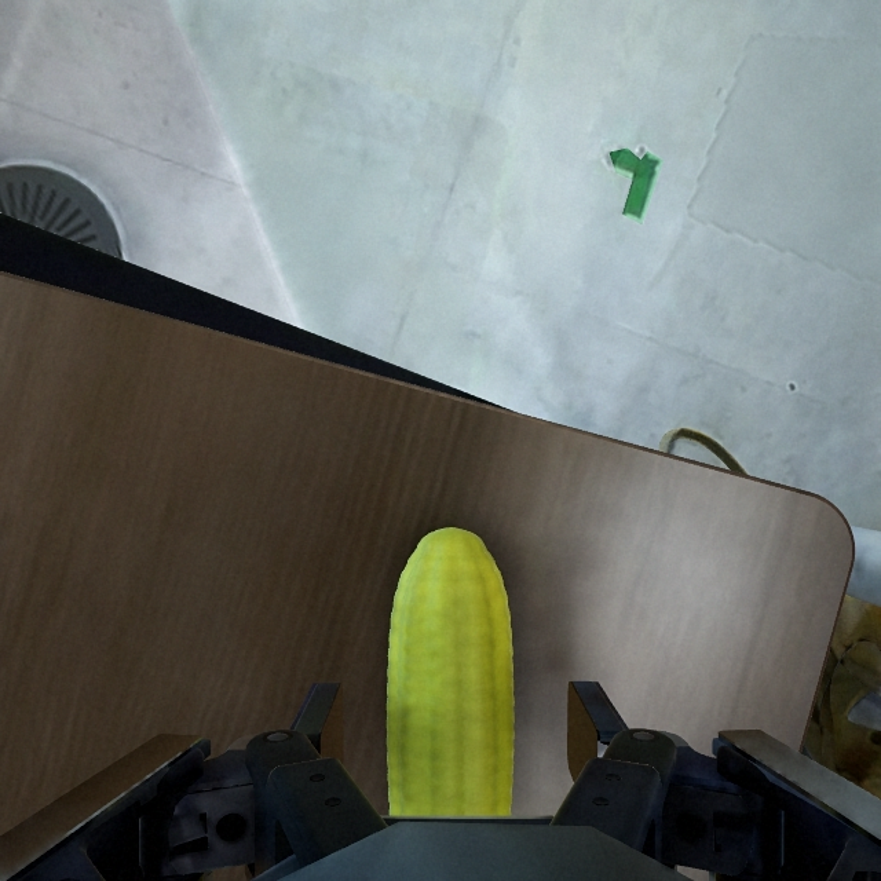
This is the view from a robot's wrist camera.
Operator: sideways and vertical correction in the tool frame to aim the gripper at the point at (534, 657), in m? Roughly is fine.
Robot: right 0.02 metres and up 0.01 metres
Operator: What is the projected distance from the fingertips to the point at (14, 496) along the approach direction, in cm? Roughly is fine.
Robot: 2 centimetres
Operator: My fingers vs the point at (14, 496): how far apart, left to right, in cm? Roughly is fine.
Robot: left 12 centimetres
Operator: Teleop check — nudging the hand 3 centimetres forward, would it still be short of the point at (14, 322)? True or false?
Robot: false
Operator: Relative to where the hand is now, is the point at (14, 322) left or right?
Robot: left
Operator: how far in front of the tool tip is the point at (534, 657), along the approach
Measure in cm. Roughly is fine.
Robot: 2 centimetres
